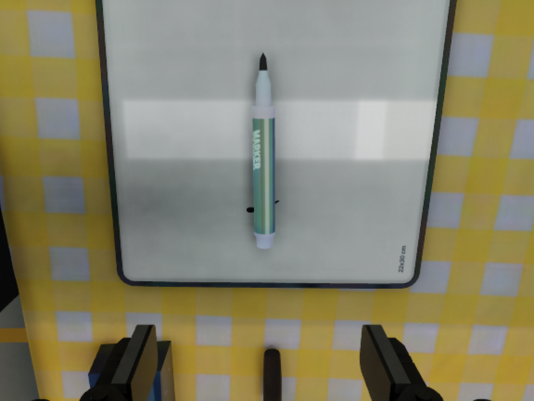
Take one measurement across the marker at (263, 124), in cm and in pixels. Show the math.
True span ≈ 13.2 cm
Opposite edges: (263, 53), (263, 248)
Span in the image = 248 - 53 = 195 px
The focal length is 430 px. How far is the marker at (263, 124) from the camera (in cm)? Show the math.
Depth = focal length × true span / span in the image = 430 × 13.2 / 195 = 29.1 cm
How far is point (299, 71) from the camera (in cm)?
28.6
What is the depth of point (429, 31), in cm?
27.9
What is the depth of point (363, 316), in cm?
34.3
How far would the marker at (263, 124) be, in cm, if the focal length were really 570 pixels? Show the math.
Depth = focal length × true span / span in the image = 570 × 13.2 / 195 = 38.6 cm
